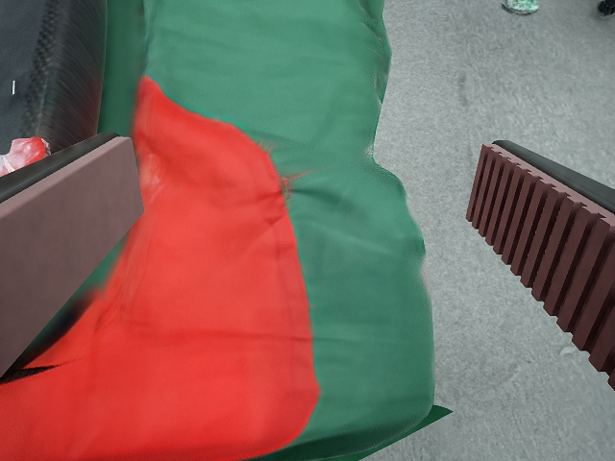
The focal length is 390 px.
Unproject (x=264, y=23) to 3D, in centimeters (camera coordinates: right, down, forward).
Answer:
(-3.8, -18.4, 34.6)

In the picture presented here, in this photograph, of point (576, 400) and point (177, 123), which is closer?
point (177, 123)

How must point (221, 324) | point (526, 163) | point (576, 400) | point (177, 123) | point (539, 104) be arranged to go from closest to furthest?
point (526, 163) → point (221, 324) → point (177, 123) → point (576, 400) → point (539, 104)

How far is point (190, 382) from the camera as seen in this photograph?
242mm

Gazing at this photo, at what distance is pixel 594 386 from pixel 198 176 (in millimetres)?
1148

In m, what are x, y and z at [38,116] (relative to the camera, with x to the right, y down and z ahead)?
(-0.155, -0.066, 0.225)

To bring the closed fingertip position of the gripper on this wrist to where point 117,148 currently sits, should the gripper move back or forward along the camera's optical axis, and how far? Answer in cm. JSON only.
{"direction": "back", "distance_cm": 2.5}

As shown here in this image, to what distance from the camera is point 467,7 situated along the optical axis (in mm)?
1429

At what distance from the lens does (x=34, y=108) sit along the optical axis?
0.23 metres

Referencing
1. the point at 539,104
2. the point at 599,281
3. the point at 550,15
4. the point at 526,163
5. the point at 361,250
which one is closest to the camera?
the point at 599,281

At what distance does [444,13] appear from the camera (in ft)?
4.65

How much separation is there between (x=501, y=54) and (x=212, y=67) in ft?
4.46

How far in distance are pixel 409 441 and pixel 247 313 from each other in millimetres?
876

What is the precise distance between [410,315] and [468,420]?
90.0cm

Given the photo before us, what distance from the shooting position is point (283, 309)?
23.4cm

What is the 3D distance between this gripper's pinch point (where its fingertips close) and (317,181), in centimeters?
14.0

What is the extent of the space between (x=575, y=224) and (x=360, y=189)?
0.18m

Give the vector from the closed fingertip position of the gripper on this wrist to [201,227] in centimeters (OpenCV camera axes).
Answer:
(-6.8, 1.7, 14.1)

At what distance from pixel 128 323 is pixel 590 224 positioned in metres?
0.26

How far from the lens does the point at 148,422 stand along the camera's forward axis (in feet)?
0.77

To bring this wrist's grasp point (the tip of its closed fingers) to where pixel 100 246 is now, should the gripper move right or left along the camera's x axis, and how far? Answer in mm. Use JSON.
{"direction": "left", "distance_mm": 41}

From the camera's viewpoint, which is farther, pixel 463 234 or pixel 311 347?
pixel 463 234

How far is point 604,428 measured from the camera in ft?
3.09

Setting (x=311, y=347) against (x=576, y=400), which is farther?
(x=576, y=400)

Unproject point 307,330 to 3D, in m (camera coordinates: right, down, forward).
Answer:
(0.000, 0.060, 0.232)

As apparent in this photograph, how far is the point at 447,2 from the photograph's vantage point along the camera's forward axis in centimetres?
143.8

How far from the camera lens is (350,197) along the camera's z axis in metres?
0.24
